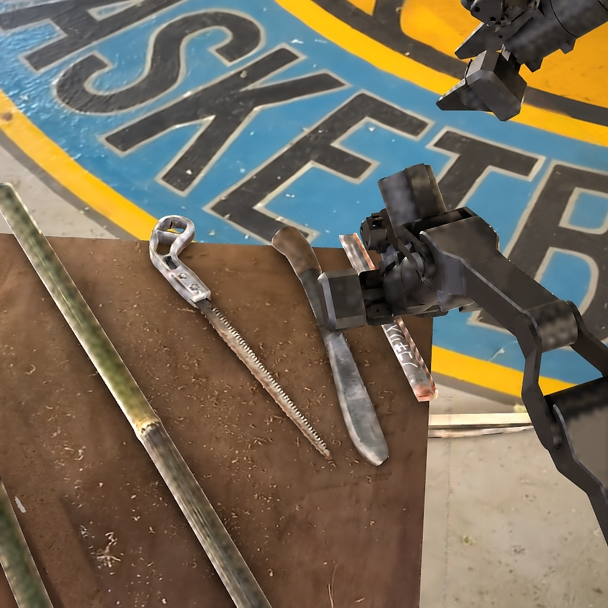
Q: distance between the pruning saw at (198, 290) and the green bamboo pole at (24, 222) in metres? Format: JSON
Answer: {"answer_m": 0.23}
What's the distance from my viewpoint to the green bamboo pole at (24, 222) in metres? Format: JSON
Answer: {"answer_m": 1.92}
Camera distance of the pruning saw at (198, 290) in metres? Format: JSON
Answer: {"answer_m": 1.85}
Could you work out the distance between the surface at (607, 180) and the machete at (338, 346) in metres? Format: JSON
Answer: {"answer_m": 1.54}
I want to know how far the machete at (338, 346) is from the camera. I need it in metres. Format: JSON
Answer: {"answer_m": 1.80}
Is the thin pale strip at (436, 422) located more distant from the camera compared to the surface at (168, 227)? Format: JSON
Answer: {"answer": true}
The surface at (341, 191) is how far from the camera in metres? Format: JSON
Answer: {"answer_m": 3.20}
